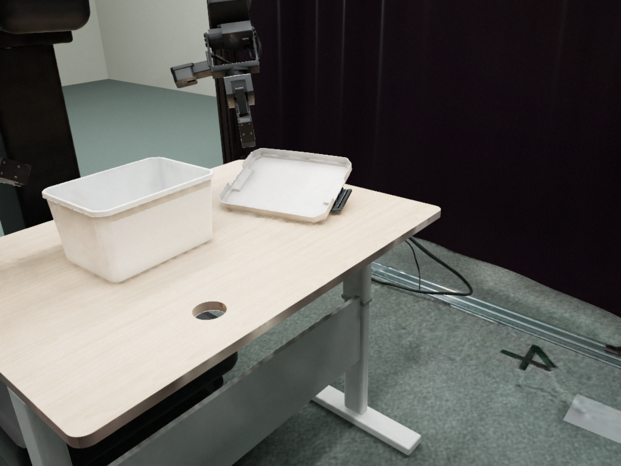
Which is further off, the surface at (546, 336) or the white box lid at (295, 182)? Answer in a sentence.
Comparing the white box lid at (295, 182) and the surface at (546, 336), the more distant object is the surface at (546, 336).
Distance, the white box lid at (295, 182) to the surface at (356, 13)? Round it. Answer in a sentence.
Measured point to point, the white box lid at (295, 182) and the surface at (356, 13) are 5 ft apart.
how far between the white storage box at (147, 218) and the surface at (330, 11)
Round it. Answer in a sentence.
distance from the white storage box at (147, 218) to the surface at (330, 11) is roughly 6 ft
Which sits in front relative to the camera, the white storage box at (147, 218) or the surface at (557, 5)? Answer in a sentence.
Between the surface at (557, 5) and the white storage box at (147, 218), the nearer to the camera turns out to be the white storage box at (147, 218).
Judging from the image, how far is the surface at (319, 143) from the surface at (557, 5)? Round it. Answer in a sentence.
The distance separating the surface at (319, 143) and the surface at (557, 5) is roughly 4 ft.
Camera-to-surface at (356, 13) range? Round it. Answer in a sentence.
Along the camera's viewing axis, the surface at (356, 13) is 8 ft out.
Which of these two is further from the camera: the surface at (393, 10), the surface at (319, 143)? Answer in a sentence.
Between the surface at (393, 10) and the surface at (319, 143), the more distant from the lens is the surface at (319, 143).
